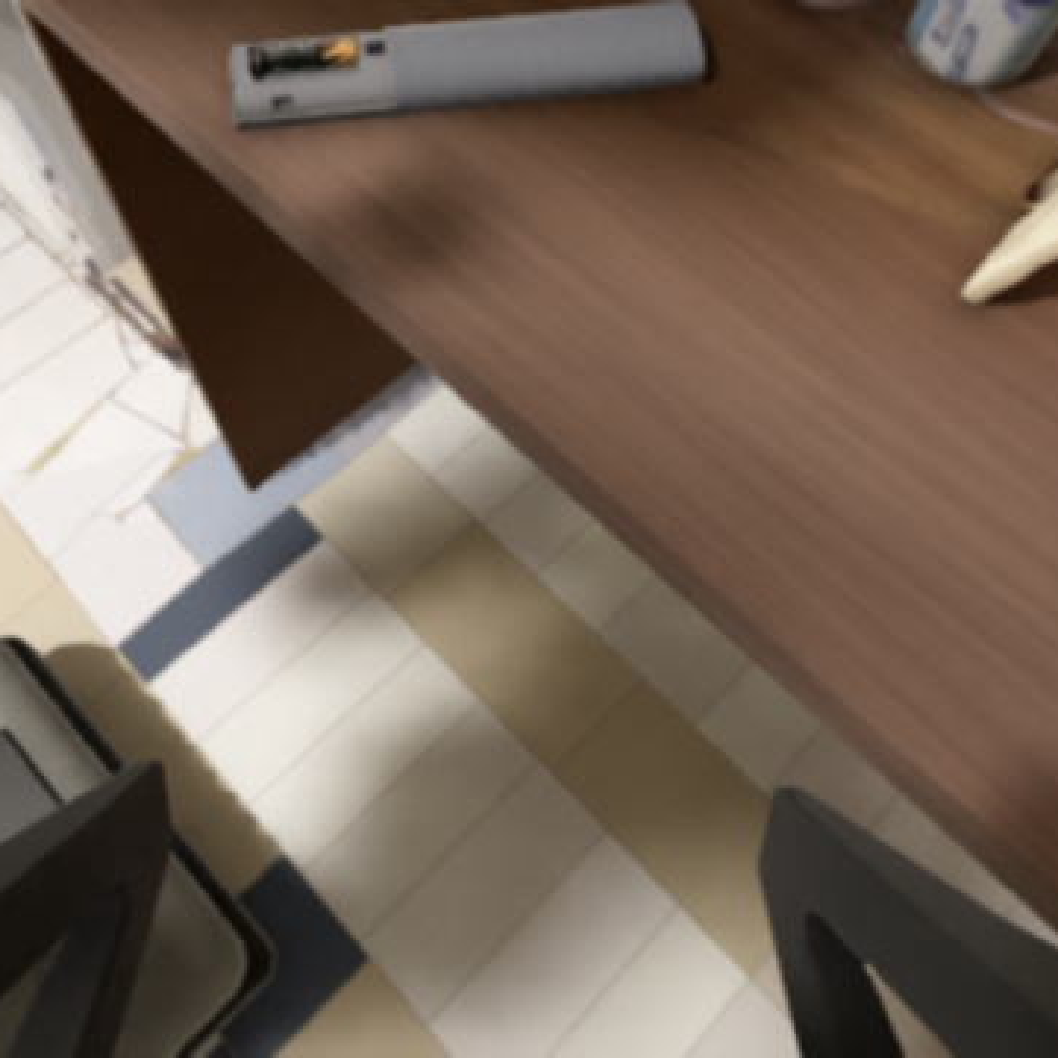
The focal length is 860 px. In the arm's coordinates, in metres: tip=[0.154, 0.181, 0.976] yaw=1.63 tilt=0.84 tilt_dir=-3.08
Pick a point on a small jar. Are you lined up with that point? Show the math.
Small jar: at (997, 54)
Going straight down, the gripper lands at: (445, 893)
Offset right in the picture ≈ 0.217 m
Offset up in the picture ≈ 0.327 m
Picture right, in the arm's axes = (cos(yaw), sin(yaw)) = (cos(1.63), sin(1.63)) = (-0.059, 0.998)
Picture up, in the arm's axes = (-sin(yaw), cos(yaw)) = (-0.998, -0.059)
Move = offset right * picture right + offset up * picture up = 0.217 * (-0.059, 0.998) + 0.327 * (-0.998, -0.059) = (-0.339, 0.197) m
New position = tip + move = (0.154, 0.181) + (-0.339, 0.197) = (-0.185, 0.378) m
Distance to move = sqrt((-0.339)^2 + 0.197^2) = 0.392 m
Lined up (within 0.02 m)? 0.392 >= 0.02, so no
